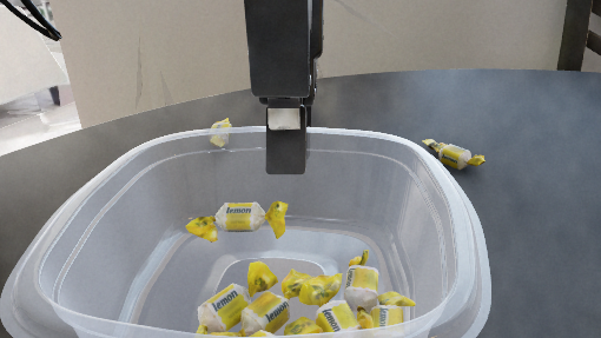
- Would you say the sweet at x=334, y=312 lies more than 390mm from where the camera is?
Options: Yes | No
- No
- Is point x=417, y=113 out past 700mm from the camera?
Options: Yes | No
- No
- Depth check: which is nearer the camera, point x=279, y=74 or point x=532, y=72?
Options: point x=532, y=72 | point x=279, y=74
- point x=279, y=74
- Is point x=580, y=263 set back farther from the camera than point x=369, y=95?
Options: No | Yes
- No
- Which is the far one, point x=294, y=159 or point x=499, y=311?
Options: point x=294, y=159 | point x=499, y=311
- point x=294, y=159
